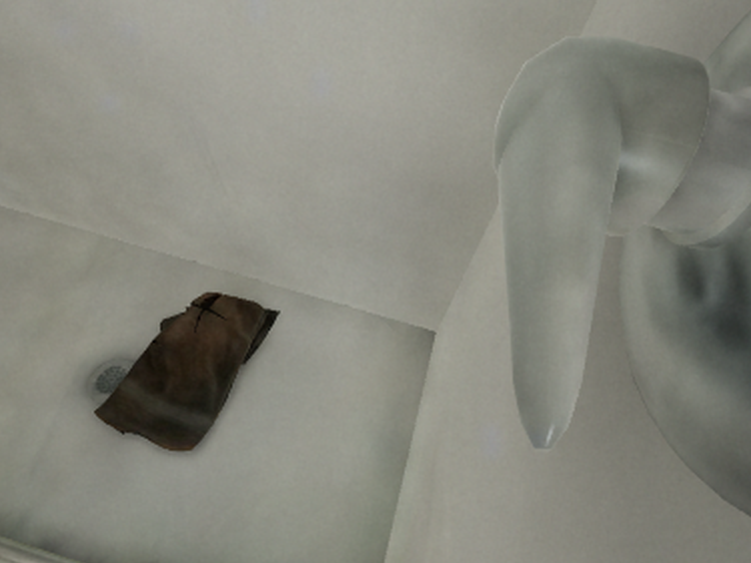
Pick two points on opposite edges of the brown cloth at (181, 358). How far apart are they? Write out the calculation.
Real size ≈ 22.8 cm
Endpoints: (153, 338), (228, 393)
Apparent size = √((228 - 153)² + (393 - 338)²) = 93 px
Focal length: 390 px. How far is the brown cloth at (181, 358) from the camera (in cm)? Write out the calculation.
Distance = focal length × real size / apparent size = 390 × 22.8 / 93 = 95.6 cm
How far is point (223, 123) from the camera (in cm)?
68.3
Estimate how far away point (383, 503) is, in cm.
91.3
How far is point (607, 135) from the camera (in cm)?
8.4
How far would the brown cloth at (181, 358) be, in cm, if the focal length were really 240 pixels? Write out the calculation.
Distance = focal length × real size / apparent size = 240 × 22.8 / 93 = 58.8 cm
